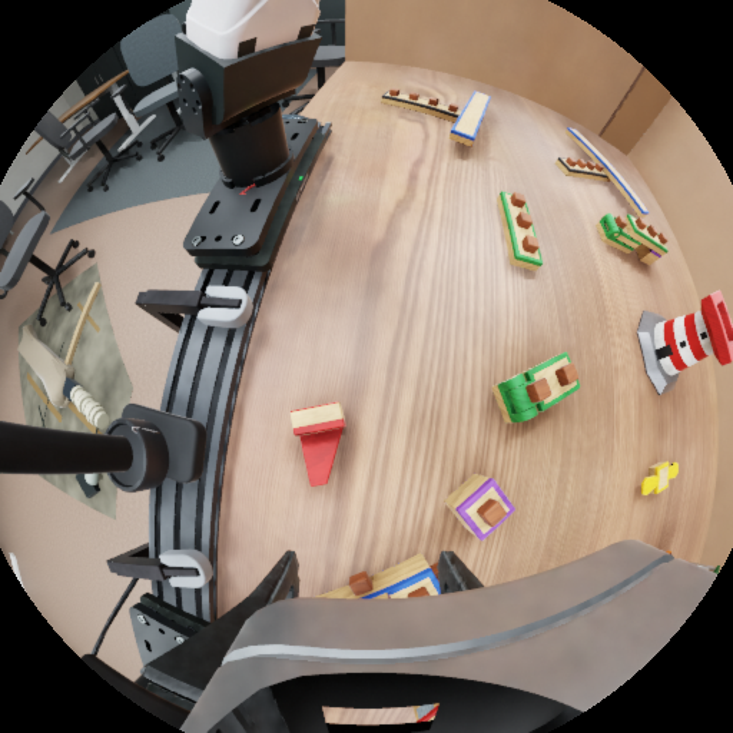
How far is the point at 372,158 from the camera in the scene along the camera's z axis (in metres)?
0.267

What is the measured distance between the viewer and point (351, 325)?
21.4cm

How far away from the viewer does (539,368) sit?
0.583 feet

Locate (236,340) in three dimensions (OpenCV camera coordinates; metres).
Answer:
(-0.095, -0.020, 0.192)

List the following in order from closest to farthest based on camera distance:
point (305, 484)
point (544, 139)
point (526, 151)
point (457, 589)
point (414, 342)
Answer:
point (457, 589) < point (305, 484) < point (414, 342) < point (526, 151) < point (544, 139)

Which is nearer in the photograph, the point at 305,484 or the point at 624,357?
the point at 305,484

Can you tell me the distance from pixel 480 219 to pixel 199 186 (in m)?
1.672

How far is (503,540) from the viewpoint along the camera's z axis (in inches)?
6.98

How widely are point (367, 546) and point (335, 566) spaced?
0.029m

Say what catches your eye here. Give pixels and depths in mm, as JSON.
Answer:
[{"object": "blue-trimmed wooden beam", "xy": [464, 132], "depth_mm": 248}, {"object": "lighthouse", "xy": [667, 355], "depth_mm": 192}, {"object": "fin", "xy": [317, 421], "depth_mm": 165}, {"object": "green-edged wooden block", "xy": [518, 241], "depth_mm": 225}, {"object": "black-trimmed wooden block", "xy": [574, 168], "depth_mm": 278}]

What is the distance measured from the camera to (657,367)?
20.3cm

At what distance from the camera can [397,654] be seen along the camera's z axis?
0.010 metres

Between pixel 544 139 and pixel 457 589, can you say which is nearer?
pixel 457 589

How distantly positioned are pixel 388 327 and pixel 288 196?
0.151 metres

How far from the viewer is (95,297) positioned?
0.995 meters

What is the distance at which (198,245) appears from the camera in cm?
17.6

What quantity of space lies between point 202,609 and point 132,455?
139mm

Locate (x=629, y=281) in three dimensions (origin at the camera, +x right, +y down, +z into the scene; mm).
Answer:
(351, -114, 248)
